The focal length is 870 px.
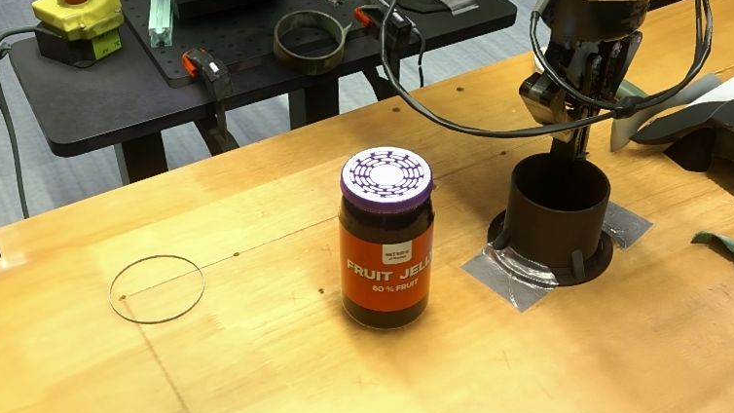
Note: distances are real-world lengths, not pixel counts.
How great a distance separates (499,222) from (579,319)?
123mm

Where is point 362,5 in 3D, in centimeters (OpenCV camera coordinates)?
(-0.6, -25.5, 110.7)

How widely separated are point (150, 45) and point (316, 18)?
0.20 meters

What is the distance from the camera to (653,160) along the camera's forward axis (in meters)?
0.85

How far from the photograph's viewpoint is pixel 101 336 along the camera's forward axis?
26.75 inches

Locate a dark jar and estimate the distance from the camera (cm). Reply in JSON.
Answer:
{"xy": [389, 242], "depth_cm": 61.9}

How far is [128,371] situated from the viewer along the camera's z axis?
0.65 meters

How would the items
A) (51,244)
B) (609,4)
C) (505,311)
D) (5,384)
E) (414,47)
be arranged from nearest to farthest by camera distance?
1. (609,4)
2. (5,384)
3. (505,311)
4. (51,244)
5. (414,47)

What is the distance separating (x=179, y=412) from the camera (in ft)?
2.05

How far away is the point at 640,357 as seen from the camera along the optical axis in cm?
66.4

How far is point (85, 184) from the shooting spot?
2207 millimetres

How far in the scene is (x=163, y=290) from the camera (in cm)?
71.8

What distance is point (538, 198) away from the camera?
2.549ft

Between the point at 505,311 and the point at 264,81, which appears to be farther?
the point at 264,81

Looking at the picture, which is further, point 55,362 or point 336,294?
point 336,294

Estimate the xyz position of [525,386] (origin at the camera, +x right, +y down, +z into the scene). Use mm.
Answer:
(116, 132, 643)

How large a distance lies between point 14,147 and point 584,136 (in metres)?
0.74

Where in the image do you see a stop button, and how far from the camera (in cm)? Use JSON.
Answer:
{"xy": [90, 16], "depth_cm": 99.6}

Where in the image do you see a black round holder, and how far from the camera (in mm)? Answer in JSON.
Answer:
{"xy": [539, 228], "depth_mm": 705}

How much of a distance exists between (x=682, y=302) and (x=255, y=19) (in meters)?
0.62
